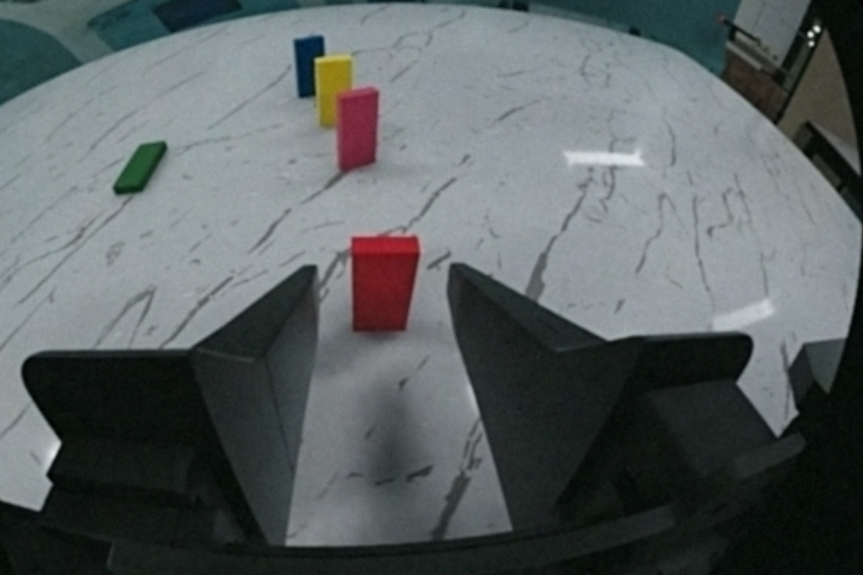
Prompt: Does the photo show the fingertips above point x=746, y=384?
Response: Yes.

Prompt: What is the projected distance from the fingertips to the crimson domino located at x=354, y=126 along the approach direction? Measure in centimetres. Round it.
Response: Approximately 10 centimetres.

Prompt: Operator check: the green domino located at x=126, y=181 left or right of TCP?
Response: Pretty sure it's left.

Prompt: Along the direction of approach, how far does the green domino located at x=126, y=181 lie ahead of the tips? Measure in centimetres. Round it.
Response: The green domino located at x=126, y=181 is 11 centimetres ahead.

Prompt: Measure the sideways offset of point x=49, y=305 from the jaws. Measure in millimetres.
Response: Just about 157 millimetres left.

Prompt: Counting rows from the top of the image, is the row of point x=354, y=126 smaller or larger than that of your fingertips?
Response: The row number is smaller for point x=354, y=126.

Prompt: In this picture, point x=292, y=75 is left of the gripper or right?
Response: That's left.

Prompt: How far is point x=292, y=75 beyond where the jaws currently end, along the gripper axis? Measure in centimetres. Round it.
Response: 23 centimetres from the fingertips.

